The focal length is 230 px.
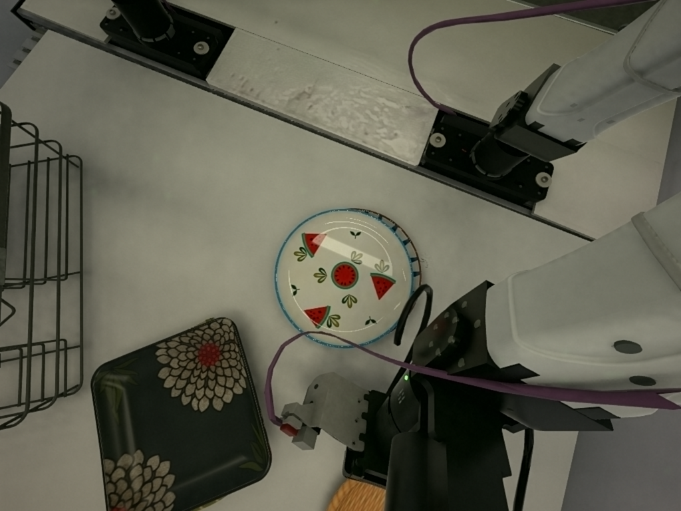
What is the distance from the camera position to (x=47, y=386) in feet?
1.098

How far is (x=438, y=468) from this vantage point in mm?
131

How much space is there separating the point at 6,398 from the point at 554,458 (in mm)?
784

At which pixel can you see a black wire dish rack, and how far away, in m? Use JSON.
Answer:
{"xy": [3, 164], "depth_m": 0.274}

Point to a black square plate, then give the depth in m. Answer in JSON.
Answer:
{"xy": [169, 398], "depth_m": 0.301}

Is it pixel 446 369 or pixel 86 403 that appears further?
pixel 86 403

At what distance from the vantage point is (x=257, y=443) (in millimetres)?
280

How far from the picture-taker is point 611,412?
0.103m

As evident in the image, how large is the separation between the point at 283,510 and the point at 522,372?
1.265ft

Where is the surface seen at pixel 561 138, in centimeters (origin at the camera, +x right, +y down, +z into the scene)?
(22.2, -11.8, 23.1)

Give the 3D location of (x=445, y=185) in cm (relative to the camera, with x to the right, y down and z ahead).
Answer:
(17.7, -11.8, 39.0)

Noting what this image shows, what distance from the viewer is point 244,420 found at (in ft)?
0.955

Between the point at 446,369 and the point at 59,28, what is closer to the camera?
the point at 446,369

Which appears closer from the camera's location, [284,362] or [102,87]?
[284,362]

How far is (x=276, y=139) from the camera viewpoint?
1.325ft

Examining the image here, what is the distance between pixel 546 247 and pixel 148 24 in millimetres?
735

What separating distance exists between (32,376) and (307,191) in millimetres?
490

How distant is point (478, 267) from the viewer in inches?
14.41

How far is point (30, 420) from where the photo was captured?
0.327 metres
